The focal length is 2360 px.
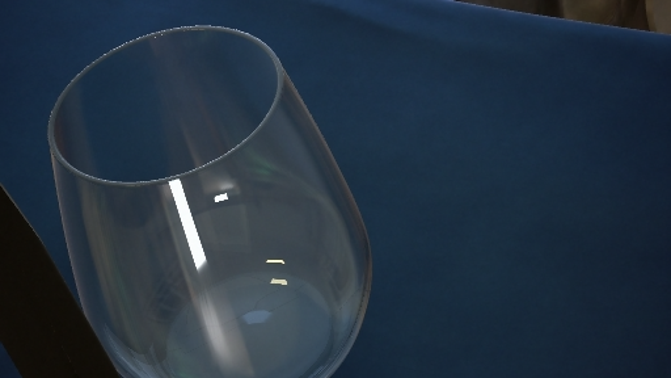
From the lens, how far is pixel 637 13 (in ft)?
6.061

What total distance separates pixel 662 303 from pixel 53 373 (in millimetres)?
560

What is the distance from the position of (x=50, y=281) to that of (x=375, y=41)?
2.196 ft

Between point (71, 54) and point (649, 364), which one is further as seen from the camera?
point (71, 54)

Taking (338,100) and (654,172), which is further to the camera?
(338,100)

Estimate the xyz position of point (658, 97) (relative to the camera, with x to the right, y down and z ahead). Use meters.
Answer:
(0.109, -0.031, 0.797)

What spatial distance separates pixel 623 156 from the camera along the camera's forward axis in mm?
780

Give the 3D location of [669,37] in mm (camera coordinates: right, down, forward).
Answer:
(116, -53, 821)

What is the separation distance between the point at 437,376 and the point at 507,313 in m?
0.032

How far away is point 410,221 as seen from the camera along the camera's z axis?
0.778m

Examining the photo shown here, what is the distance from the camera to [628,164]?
2.549 feet

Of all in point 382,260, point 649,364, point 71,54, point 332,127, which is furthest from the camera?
point 71,54

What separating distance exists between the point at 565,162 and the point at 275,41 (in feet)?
0.431

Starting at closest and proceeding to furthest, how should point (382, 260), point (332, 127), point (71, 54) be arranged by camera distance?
1. point (382, 260)
2. point (332, 127)
3. point (71, 54)

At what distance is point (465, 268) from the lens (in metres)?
0.758

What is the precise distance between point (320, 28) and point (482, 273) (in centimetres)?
14.5

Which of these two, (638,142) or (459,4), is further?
(459,4)

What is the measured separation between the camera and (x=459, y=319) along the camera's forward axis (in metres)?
0.743

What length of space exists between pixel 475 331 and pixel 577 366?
3.7 cm

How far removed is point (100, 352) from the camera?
0.186 metres

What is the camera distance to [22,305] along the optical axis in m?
0.181

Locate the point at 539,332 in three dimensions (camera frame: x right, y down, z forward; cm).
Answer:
(6.3, 4.5, 73.3)

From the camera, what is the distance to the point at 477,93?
0.816 m
